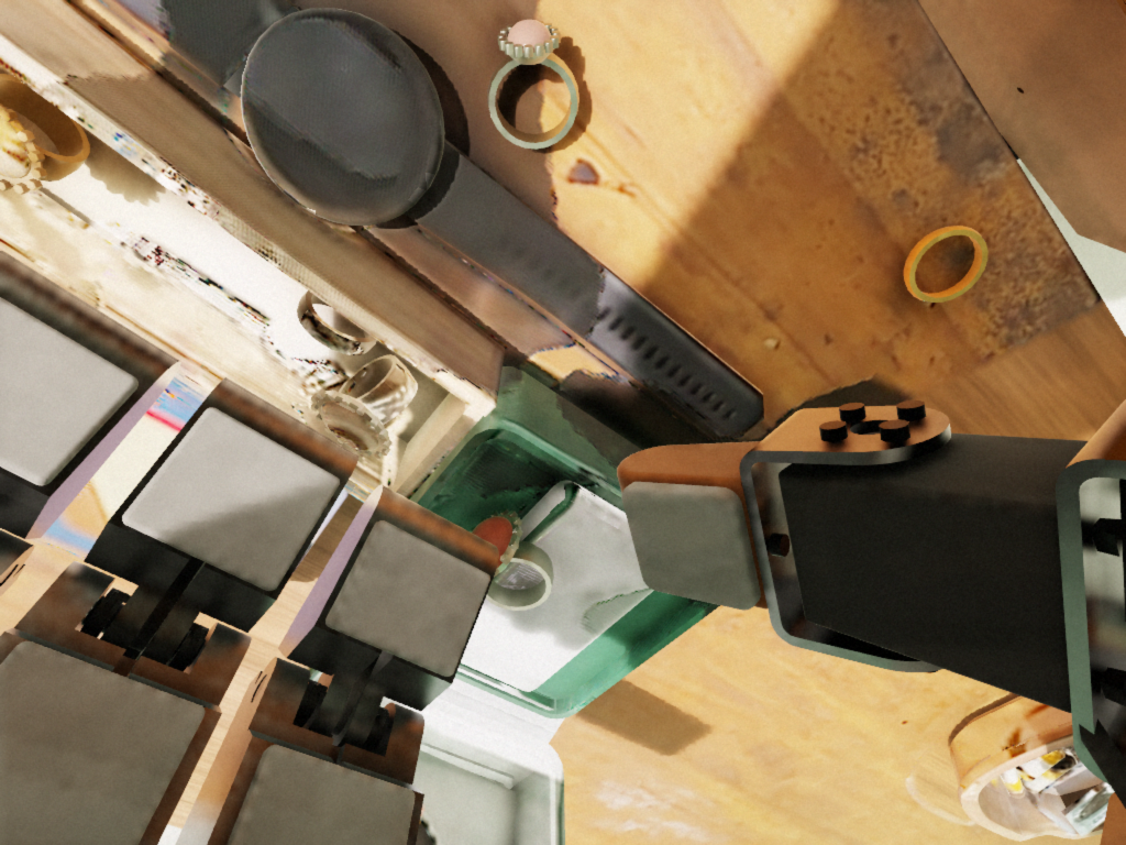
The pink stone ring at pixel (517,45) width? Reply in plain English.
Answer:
Best guess: 2.0 cm.
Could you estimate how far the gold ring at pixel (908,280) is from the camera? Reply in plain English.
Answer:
Roughly 17.2 cm.
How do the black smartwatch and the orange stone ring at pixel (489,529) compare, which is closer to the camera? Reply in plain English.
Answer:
The black smartwatch is nearer.
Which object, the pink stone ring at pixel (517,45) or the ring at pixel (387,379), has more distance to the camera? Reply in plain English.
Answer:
The more distant is the ring.
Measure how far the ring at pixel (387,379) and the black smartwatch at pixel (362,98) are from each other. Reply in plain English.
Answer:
Straight line: 6.8 cm.
